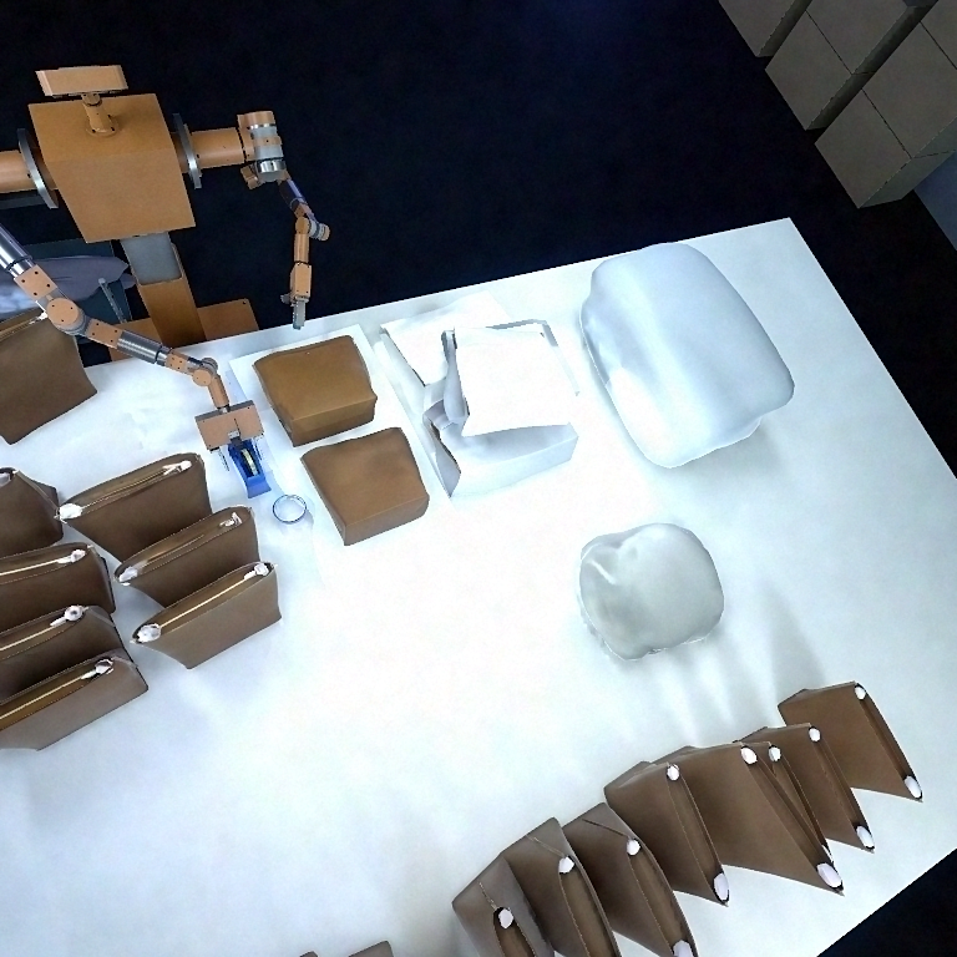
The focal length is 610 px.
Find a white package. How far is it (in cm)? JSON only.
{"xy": [495, 390], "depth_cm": 174.2}
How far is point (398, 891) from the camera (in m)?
1.558
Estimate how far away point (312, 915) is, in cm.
150.0
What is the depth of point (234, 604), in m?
1.466
